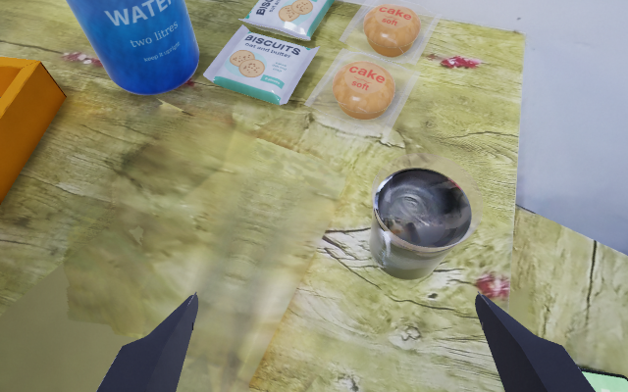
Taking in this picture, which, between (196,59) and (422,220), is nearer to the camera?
(422,220)

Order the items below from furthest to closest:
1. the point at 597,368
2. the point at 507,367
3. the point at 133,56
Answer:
the point at 597,368
the point at 133,56
the point at 507,367

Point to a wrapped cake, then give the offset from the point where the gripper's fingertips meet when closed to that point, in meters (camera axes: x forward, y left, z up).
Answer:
(394, 42), offset (0.288, -0.080, 0.200)

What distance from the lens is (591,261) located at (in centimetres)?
68.7

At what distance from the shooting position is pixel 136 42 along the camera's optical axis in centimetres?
39.5

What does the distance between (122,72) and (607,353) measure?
0.753 m

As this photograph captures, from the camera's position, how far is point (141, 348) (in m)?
0.118

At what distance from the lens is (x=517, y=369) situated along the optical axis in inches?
4.76

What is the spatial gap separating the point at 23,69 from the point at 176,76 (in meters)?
0.144

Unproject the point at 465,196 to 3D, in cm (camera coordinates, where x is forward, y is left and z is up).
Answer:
(30.8, -11.3, 0.0)

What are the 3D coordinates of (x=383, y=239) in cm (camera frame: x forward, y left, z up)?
(30.6, -5.1, -3.2)

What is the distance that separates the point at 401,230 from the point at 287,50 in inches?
10.03

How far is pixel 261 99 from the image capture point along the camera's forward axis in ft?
1.468

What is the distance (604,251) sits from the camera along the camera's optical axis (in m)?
0.695

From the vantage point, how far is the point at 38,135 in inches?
16.82

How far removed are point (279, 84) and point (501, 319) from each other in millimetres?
354

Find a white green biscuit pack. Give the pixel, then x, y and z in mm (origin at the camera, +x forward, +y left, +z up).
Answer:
[236, 71], at (443, 82, 134)

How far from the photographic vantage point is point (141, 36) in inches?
15.44

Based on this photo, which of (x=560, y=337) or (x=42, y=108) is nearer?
(x=42, y=108)
